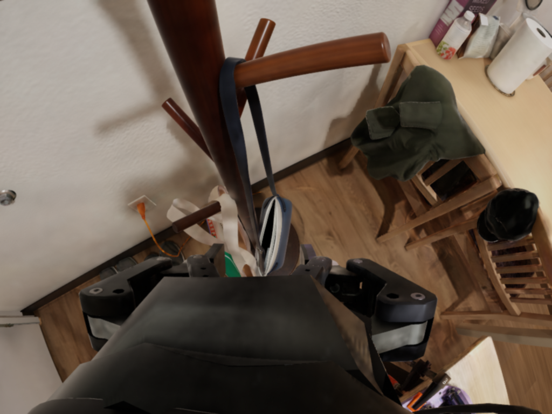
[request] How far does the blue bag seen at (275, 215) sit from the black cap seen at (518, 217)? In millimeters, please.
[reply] 673 mm
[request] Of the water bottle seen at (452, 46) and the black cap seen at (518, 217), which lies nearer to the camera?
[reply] the black cap
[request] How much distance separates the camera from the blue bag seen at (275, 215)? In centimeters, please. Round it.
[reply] 73 cm
